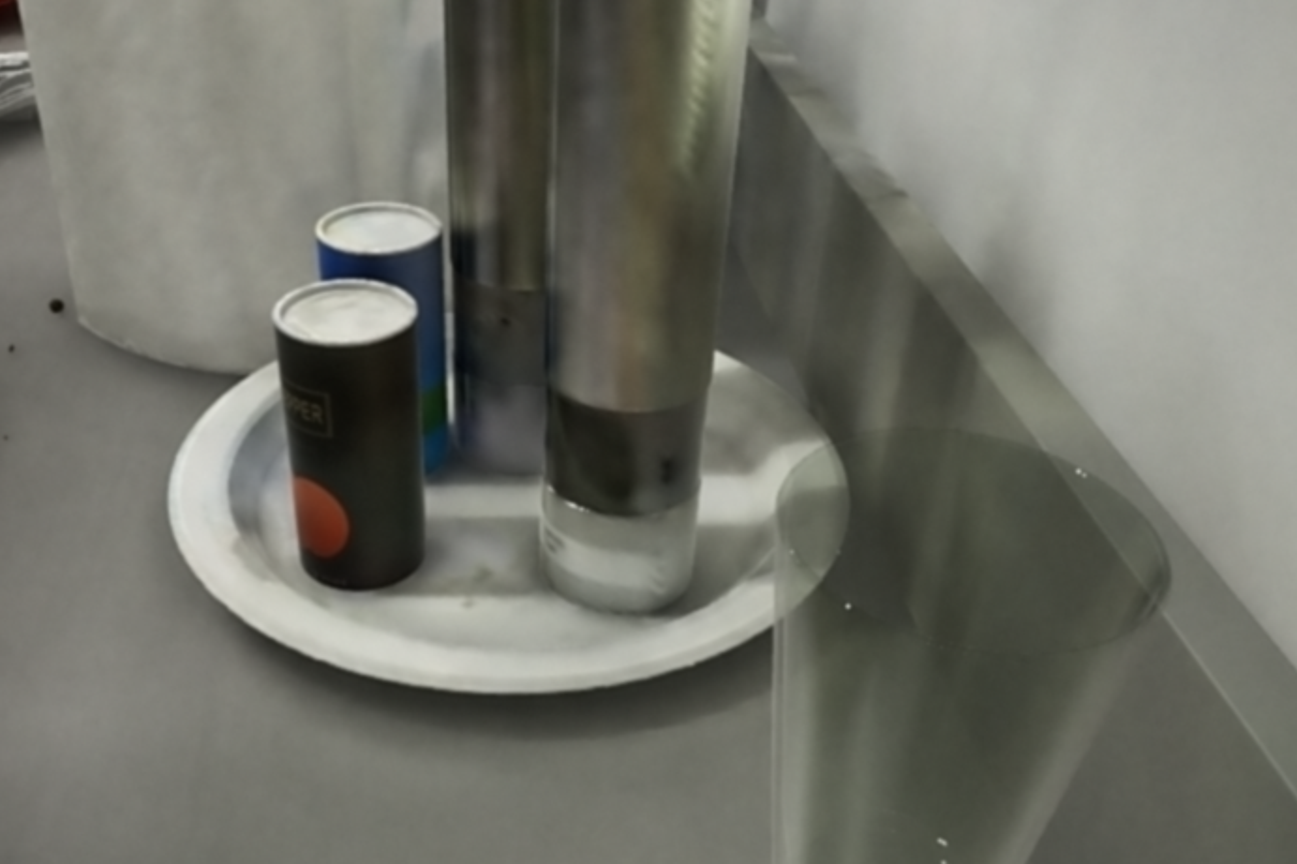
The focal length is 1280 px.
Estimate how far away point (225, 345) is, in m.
0.513
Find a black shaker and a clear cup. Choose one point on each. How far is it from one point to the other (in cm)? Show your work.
Black shaker: pixel (338, 446), depth ≈ 37.5 cm
Clear cup: pixel (975, 551), depth ≈ 29.3 cm
Gap across the image ≈ 16.4 cm
Depth gap = 37.5 - 29.3 = 8.2 cm
Distance = √(gap across the image² + depth gap²) = √(16.4² + 8.2²) = 18.3 cm
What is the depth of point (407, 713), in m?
0.366
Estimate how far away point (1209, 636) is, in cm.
25.9
